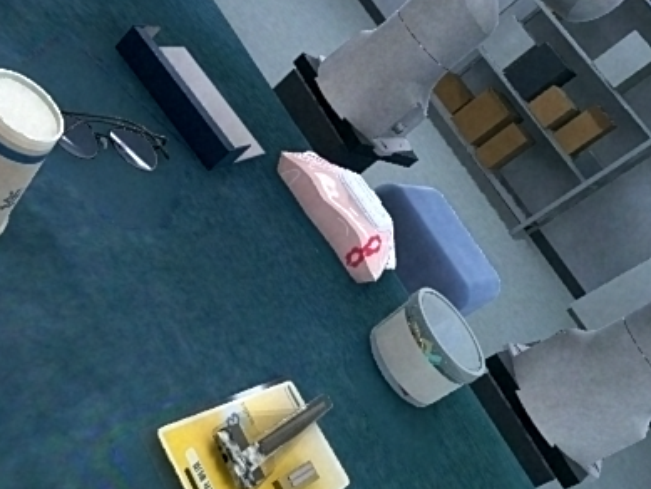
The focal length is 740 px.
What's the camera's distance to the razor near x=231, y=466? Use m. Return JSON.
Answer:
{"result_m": 0.450}
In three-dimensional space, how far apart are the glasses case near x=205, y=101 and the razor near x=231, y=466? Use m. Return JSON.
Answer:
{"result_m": 0.440}
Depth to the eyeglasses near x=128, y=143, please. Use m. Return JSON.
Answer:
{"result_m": 0.608}
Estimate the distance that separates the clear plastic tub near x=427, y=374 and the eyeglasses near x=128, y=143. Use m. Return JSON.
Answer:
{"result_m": 0.343}
